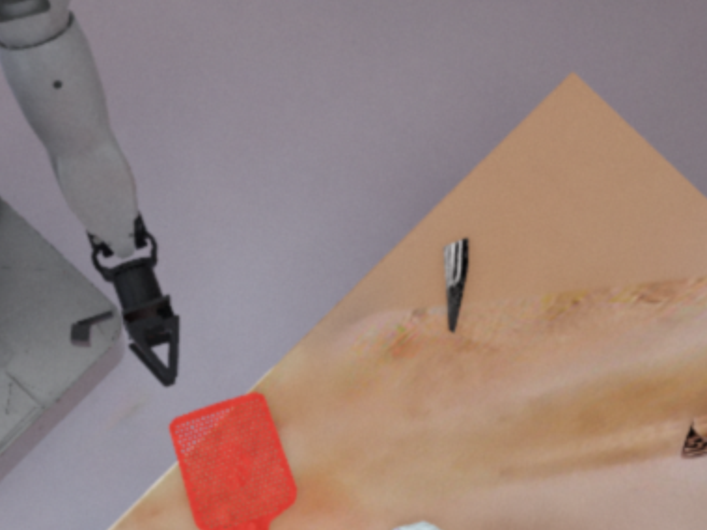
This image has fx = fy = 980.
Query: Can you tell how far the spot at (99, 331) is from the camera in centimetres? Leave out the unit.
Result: 152
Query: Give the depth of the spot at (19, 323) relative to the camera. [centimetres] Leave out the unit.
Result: 150
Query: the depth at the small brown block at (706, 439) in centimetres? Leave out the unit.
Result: 139
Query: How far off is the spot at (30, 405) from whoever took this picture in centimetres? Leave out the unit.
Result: 147
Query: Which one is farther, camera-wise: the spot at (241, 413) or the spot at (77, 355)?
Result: spot at (77, 355)
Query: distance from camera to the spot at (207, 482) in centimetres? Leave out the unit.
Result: 126
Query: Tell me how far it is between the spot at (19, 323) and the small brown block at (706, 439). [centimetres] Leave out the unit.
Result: 103
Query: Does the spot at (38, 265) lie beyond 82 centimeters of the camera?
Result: yep
